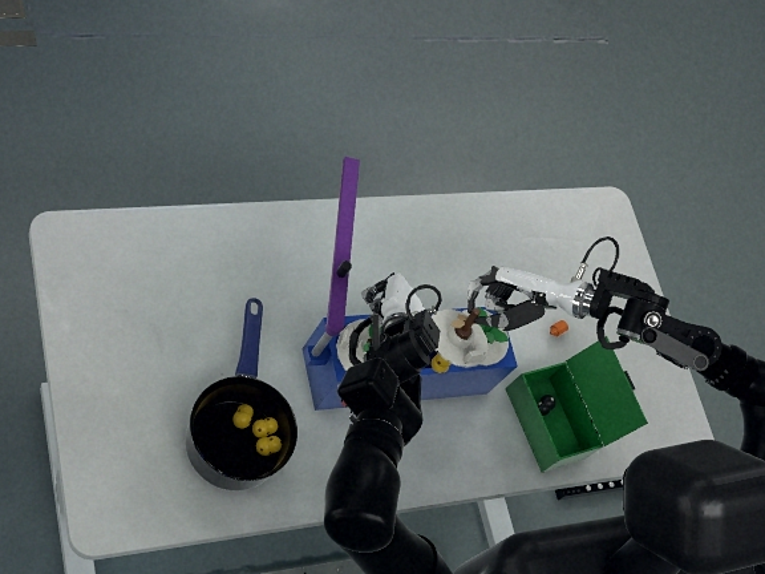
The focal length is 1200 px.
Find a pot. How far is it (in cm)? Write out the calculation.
Location: (213, 437)
Edge pixels: (215, 381), (297, 423)
Size in pixels = sqrt((297 - 215)**2 + (423 - 381)**2) = 92 px
Actual size ~ 14.7 cm
Distance = focal length * actual size / size in pixels = 1200 * 14.7 / 92 = 191.7 cm
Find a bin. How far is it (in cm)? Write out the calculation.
Location: (570, 444)
Edge pixels: (523, 429), (632, 382)
Size in pixels = sqrt((632 - 523)**2 + (429 - 382)**2) = 119 px
Actual size ~ 20.9 cm
Distance = focal length * actual size / size in pixels = 1200 * 20.9 / 119 = 210.8 cm
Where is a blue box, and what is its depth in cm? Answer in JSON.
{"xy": [331, 371], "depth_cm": 193.9}
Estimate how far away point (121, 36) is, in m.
3.159
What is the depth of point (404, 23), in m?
3.487
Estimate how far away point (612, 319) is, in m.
2.305
